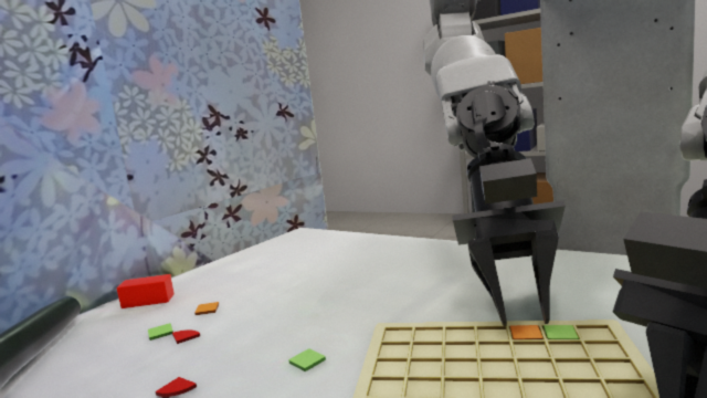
Question: How far is pixel column 101, row 357 from me, looking through this camera, in centimeters?
Answer: Around 50.1 centimetres.

Question: How far is the green square tile seen at column 310, row 357 from me, looking through this camera, in centimeters?
Answer: Around 44.4 centimetres.

Question: How far is pixel column 621, row 374 from me, looking through this camera, in centimeters?
Answer: Around 36.8 centimetres.

Question: How far is the red block seen at column 164, row 283 from me, looking through this camera, in centimeters?
Answer: Around 62.4 centimetres.

Question: How far is the red quarter circle tile seen at column 169, row 391 from me, looking through this camera, in centimeters?
Answer: Around 41.5 centimetres.

Question: How far is the orange square tile seen at column 529, row 331 from me, looking through this camera, in centimeters?
Answer: Around 43.9 centimetres.

Question: Quick one: depth of the black tube seen at column 20, row 342, in centimeters?
Answer: Around 48.0 centimetres.

